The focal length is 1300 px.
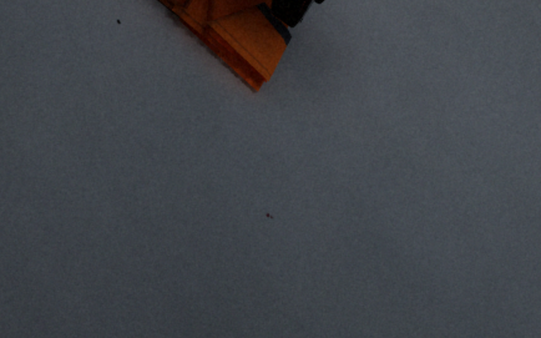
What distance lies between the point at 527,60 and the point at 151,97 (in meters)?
0.527

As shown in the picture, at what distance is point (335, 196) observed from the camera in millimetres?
935

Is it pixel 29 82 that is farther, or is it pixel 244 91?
pixel 244 91

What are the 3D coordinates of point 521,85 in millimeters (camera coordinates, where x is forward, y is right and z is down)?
(1228, 239, -79)

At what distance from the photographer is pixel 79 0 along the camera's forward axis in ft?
2.839

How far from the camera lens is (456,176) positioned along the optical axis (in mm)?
1060

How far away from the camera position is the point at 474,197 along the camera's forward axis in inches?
41.74

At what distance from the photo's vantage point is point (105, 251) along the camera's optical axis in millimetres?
758

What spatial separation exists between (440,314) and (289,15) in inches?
9.59

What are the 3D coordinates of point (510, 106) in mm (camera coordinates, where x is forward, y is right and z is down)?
(1189, 221, -57)

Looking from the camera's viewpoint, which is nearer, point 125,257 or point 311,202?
point 125,257

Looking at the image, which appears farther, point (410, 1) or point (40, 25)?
point (410, 1)

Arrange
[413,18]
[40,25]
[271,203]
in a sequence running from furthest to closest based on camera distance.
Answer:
[413,18], [271,203], [40,25]

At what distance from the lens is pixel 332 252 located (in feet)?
2.943

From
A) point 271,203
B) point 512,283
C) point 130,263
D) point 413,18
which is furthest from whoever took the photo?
point 413,18

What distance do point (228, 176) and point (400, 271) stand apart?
157 mm

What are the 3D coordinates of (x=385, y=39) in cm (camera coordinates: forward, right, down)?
(110.5, 9.8, -11.1)

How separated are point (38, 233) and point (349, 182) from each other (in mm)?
294

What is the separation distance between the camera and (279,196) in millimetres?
893

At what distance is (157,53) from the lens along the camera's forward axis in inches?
35.04

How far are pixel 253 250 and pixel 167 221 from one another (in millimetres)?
68

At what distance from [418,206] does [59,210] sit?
1.120ft

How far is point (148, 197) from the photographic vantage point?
806 mm
